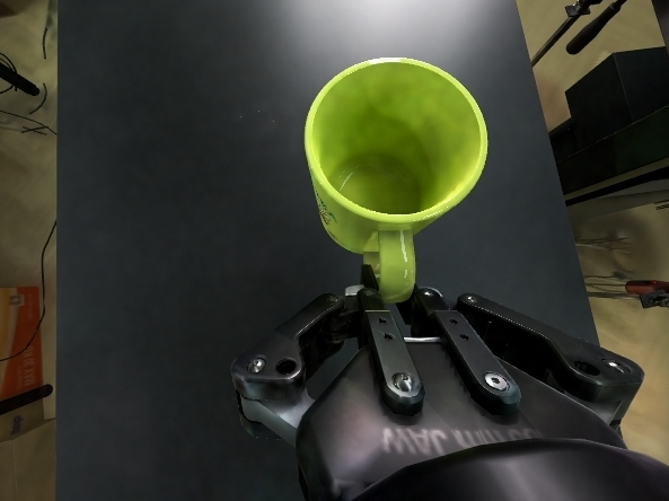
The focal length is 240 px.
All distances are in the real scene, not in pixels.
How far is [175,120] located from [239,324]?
0.993ft

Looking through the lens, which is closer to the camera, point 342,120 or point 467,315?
point 467,315

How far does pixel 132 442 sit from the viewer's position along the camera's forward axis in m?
0.297

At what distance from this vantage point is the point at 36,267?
104.2 cm

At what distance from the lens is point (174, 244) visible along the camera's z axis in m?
0.325

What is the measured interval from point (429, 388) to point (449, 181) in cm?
10.7

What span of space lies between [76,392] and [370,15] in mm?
656

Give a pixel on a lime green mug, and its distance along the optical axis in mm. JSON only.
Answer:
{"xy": [375, 177], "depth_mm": 200}

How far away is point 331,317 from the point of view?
0.359 ft

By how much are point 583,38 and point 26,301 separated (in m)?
1.917

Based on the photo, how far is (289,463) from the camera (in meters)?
0.294

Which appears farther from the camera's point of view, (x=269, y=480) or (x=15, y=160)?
(x=15, y=160)

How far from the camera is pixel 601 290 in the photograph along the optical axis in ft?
3.419

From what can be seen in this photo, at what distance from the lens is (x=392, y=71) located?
12.4 centimetres

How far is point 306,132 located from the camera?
114 millimetres

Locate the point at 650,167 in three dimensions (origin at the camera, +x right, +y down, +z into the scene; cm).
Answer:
(56.1, -14.7, 43.4)

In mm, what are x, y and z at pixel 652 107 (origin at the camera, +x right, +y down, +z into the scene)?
(663, -297, 509)

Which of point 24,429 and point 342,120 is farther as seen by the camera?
point 24,429
